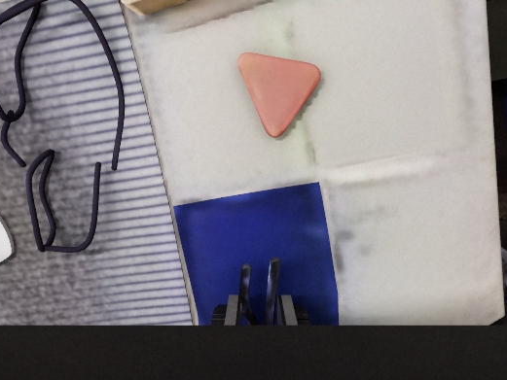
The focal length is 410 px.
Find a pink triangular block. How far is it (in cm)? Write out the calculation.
Location: (269, 90)
Endpoints: (251, 99), (319, 69)
Size in the image = sqrt((319 - 251)^2 + (99 - 69)^2) = 74 px
Real size: about 3.7 cm
Distance = focal length * real size / size in the image = 410 * 3.7 / 74 = 20.5 cm
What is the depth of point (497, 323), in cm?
117.1
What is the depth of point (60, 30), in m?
0.209
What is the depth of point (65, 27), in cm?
20.9
